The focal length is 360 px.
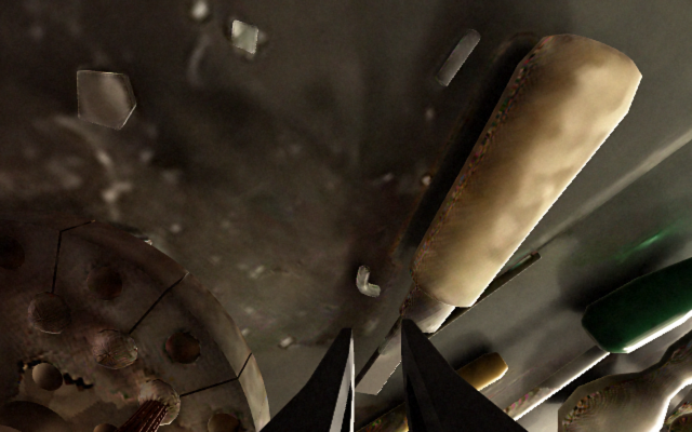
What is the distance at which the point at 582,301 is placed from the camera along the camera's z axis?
172 mm

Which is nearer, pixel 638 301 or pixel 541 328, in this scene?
pixel 638 301

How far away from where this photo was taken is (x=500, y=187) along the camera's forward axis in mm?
100

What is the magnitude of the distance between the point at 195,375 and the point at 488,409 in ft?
0.245

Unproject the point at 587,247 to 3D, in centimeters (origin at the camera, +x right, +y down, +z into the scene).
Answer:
(10.4, 1.4, 15.6)

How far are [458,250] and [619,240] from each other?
3.79 inches

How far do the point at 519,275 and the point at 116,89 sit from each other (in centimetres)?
16.0

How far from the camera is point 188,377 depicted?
0.097 m

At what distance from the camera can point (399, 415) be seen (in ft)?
0.585

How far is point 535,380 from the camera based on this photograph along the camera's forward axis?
0.197m

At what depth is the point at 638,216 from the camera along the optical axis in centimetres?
15.2

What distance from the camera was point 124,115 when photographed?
0.311 ft

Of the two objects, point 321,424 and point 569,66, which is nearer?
point 321,424

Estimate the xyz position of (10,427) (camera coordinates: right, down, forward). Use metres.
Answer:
(-0.088, 0.055, 0.095)

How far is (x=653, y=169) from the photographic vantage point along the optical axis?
0.141 m

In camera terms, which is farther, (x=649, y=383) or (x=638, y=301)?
(x=649, y=383)

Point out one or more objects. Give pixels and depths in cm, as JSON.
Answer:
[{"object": "small bent cylinder", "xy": [361, 271], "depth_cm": 13.3}, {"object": "beige wooden handled chisel", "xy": [594, 90], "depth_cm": 8.7}, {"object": "green screwdriver", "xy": [657, 296], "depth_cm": 15.2}, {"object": "small pentagonal chip", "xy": [118, 97], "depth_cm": 9.3}]

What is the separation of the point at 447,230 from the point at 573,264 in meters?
0.086
